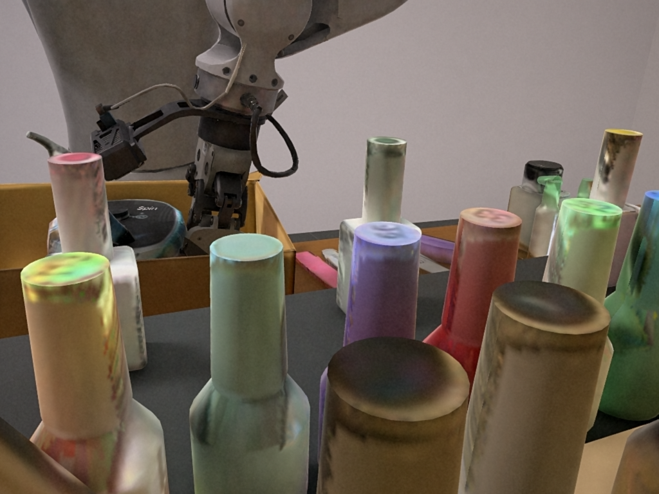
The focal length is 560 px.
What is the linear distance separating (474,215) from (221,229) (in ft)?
1.308

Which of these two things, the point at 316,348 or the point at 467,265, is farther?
the point at 316,348

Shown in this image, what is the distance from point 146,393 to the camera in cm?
19.1

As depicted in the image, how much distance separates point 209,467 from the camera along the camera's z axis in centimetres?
13.1

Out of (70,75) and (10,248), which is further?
(70,75)

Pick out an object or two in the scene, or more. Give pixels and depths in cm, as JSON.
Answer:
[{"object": "nail polish bottle", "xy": [253, 439], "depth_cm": 12.7}]

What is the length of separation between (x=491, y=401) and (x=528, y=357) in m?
0.010

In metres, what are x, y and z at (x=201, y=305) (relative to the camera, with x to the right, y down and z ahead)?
(-0.111, 0.050, 0.480)

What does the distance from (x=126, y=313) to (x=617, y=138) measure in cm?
22.3

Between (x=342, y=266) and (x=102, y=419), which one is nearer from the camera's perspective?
(x=102, y=419)

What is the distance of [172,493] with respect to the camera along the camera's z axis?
0.152 meters

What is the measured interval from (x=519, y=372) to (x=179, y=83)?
28.93 inches

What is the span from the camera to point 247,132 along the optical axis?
1.688 ft

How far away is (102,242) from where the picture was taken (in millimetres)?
184

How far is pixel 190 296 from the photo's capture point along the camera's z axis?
0.474m

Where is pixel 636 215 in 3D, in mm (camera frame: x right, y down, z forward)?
(148, -15, 267)

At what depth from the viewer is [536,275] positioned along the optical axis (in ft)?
0.959

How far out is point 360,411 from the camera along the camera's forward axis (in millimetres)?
57
